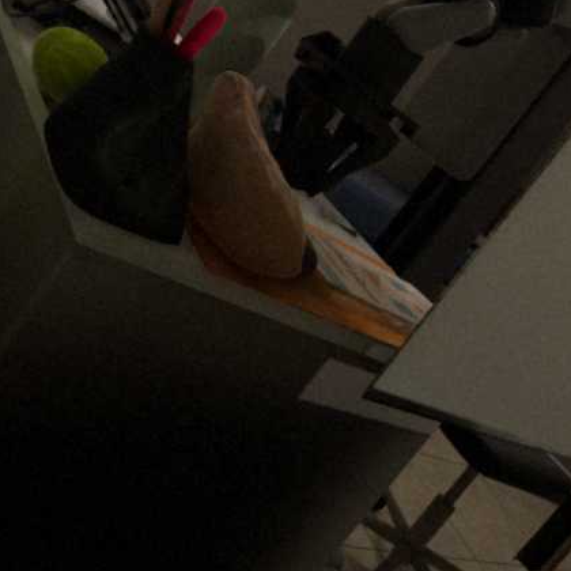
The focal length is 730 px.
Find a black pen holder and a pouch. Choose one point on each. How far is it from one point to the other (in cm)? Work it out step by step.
Black pen holder: at (136, 158), depth ≈ 44.8 cm
Pouch: at (268, 219), depth ≈ 46.1 cm
Offset across the image ≈ 8.7 cm
Depth offset = 46.1 - 44.8 = 1.3 cm
Total distance = √(offset across the image² + depth offset²) = √(8.7² + 1.3²) = 8.8 cm
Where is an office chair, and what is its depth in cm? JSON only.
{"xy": [528, 476], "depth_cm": 151.2}
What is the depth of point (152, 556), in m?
0.592
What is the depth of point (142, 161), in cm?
45.1
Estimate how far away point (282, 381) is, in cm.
56.7
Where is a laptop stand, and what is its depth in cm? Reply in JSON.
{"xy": [31, 4], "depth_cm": 73.4}
